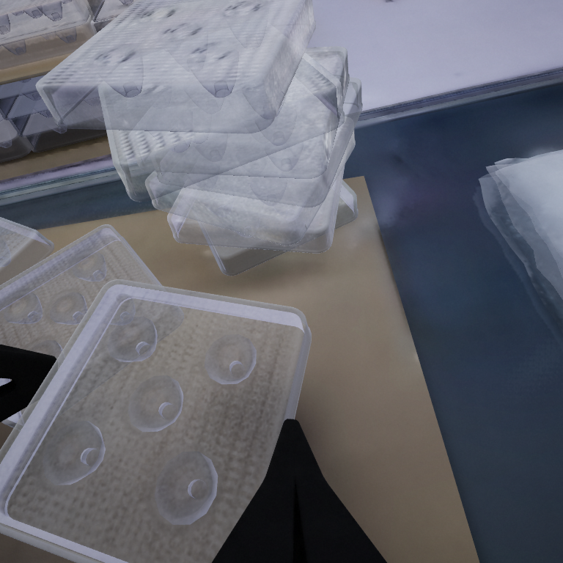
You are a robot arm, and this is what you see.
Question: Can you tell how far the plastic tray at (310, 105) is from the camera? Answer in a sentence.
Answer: I'd estimate 0.144 m.

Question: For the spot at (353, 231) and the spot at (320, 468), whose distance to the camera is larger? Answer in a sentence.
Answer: The more distant is the spot at (353, 231).

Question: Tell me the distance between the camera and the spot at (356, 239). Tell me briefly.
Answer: 0.230 m or so.

